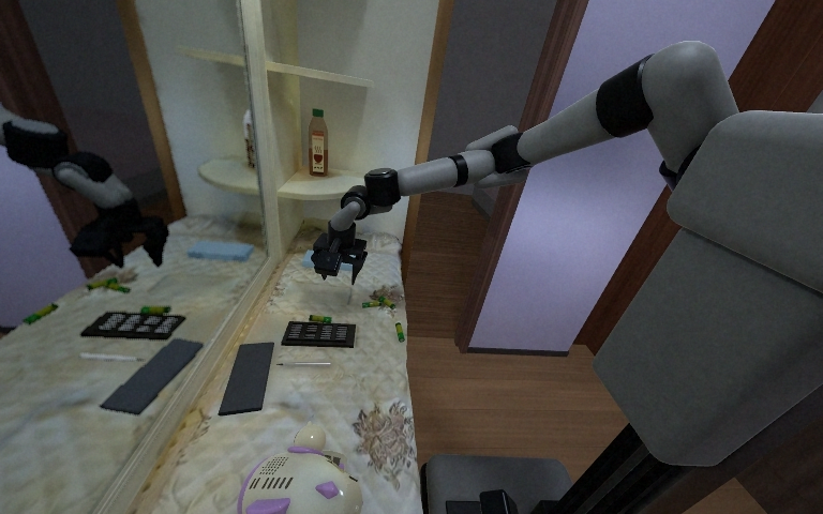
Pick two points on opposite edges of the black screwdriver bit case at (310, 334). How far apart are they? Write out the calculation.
Real span ≈ 14.7 cm
Opposite edges: (284, 333), (354, 336)
Span in pixels = √((354 − 284)² + (336 − 333)²) = 70 px
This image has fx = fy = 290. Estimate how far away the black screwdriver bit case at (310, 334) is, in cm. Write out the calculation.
Depth = focal length × real span / span in pixels = 290 × 14.7 / 70 = 60.9 cm
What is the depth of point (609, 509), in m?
0.565
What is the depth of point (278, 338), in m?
0.608
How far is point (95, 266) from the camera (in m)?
0.289
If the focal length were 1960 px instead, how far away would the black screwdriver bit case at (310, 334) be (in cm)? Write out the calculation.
Depth = focal length × real span / span in pixels = 1960 × 14.7 / 70 = 411.6 cm
